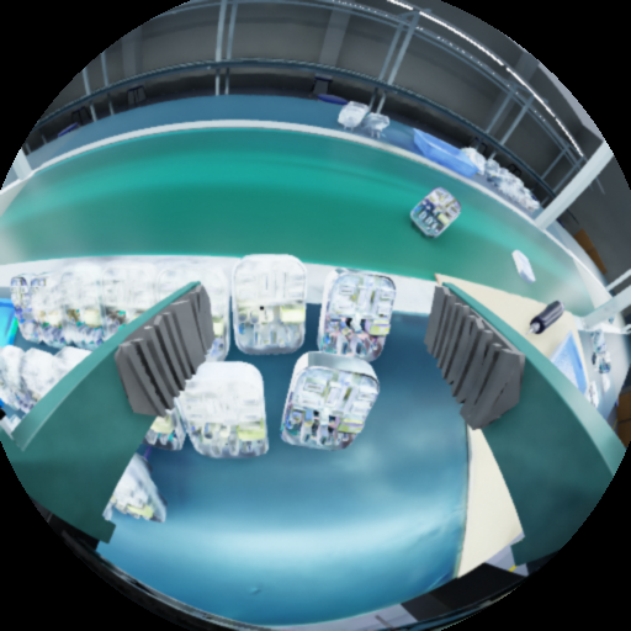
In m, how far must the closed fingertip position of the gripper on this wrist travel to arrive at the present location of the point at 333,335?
0.127

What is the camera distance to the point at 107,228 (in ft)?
0.764

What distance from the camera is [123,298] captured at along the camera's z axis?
5.67 inches

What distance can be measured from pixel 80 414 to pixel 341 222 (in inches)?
13.04

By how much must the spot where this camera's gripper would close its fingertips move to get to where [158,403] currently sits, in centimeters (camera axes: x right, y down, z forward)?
(-4.2, 2.3, -3.2)

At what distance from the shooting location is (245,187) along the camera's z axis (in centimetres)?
30.7

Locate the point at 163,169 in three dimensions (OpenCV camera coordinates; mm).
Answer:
(-278, -266, 304)

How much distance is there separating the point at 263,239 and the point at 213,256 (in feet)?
0.210

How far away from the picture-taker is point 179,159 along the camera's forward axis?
1.057 feet

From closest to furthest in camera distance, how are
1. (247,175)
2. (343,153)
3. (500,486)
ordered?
(500,486) < (247,175) < (343,153)

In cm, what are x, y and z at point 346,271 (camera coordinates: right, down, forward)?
(2.4, -3.3, 17.6)

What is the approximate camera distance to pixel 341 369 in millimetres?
143

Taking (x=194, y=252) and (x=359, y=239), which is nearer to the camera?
(x=194, y=252)

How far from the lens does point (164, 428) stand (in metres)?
0.126

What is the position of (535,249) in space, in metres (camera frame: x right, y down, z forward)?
(0.712, -0.213, 0.496)

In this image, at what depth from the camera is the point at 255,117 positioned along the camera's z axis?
1.456 ft

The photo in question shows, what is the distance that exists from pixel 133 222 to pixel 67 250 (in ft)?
0.440

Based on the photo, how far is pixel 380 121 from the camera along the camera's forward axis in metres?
0.453

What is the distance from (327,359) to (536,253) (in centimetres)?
80.5

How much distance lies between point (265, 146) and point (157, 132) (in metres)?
0.324

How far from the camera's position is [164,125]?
1.272 feet

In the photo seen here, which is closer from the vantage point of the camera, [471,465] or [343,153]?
[471,465]

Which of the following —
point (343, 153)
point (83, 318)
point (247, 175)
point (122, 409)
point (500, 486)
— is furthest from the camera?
point (343, 153)

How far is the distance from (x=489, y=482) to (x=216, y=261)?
1.405 ft

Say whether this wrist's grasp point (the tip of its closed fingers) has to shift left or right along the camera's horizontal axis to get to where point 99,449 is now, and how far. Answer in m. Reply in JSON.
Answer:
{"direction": "left", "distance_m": 0.046}

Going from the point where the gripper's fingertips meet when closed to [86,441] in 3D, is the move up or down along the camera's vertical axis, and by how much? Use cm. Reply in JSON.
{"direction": "down", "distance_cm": 2.6}

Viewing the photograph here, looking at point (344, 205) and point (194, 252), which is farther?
point (344, 205)
